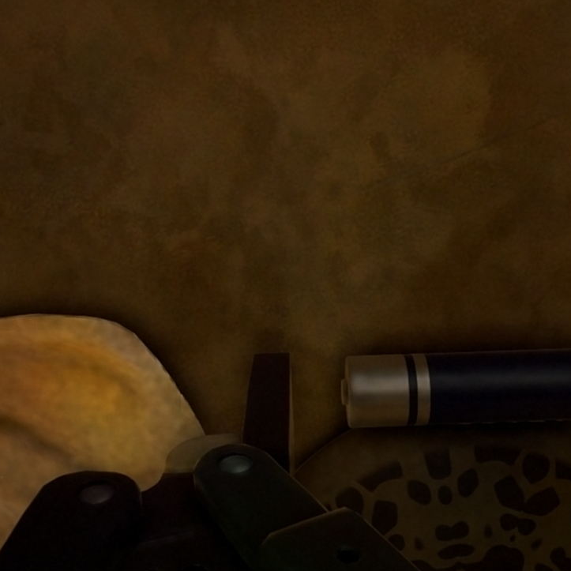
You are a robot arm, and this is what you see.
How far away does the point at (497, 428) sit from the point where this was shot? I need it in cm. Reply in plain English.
From the viewpoint of this photo, the point at (497, 428) is 17.7 centimeters away.
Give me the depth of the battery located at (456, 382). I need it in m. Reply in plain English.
Along the camera's viewing axis, the battery located at (456, 382) is 0.167 meters out.
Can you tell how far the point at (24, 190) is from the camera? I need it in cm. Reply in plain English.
In camera coordinates, the point at (24, 190) has a depth of 16.5 centimeters.
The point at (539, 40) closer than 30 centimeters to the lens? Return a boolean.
true
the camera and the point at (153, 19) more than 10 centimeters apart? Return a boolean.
true
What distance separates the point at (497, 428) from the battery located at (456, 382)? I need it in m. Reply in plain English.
A straight line from the point at (497, 428) to the battery located at (456, 382) would be 0.018 meters long.
